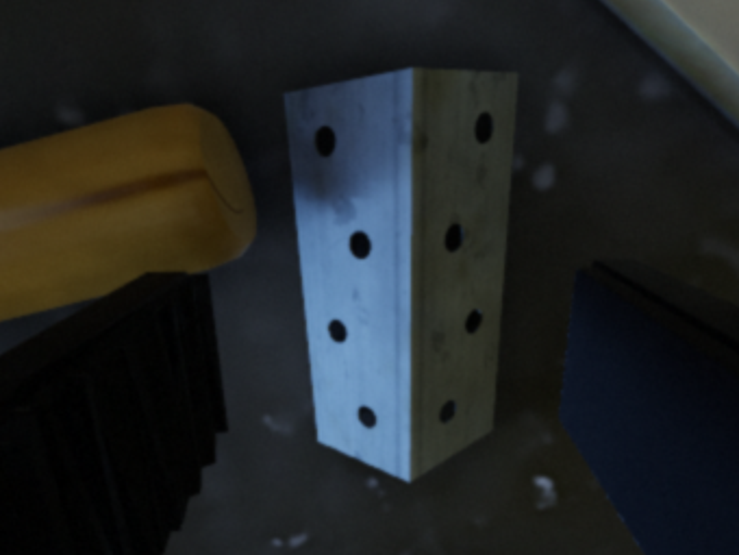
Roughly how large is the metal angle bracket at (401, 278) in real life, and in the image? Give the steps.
Physical size ≈ 8.3 cm
Endpoints: (401, 69), (401, 478)
Size in the image = 478 - 69 = 409 px
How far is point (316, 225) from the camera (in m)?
0.110
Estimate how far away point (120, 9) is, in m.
0.099
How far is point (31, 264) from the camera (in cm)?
8.8
